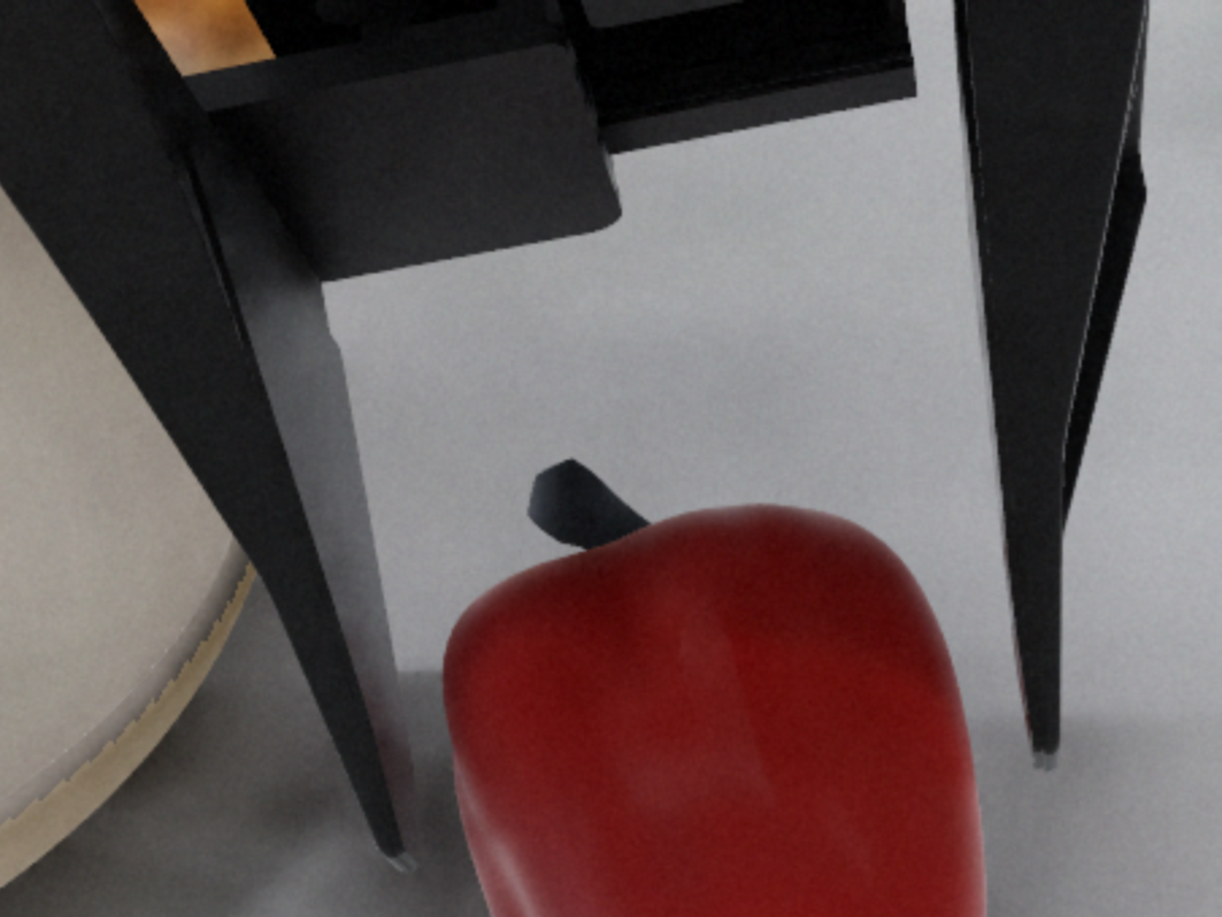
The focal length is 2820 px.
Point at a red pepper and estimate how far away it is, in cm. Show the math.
Pixel: (631, 839)
Edge pixels: (473, 860), (973, 760)
Apparent span = √((973 - 473)² + (860 - 760)²) = 510 px
Real span ≈ 5.9 cm
Distance = focal length × real span / apparent span = 2820 × 5.9 / 510 = 32.6 cm
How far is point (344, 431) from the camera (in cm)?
35.3
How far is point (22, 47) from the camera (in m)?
0.276
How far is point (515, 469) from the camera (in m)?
0.435
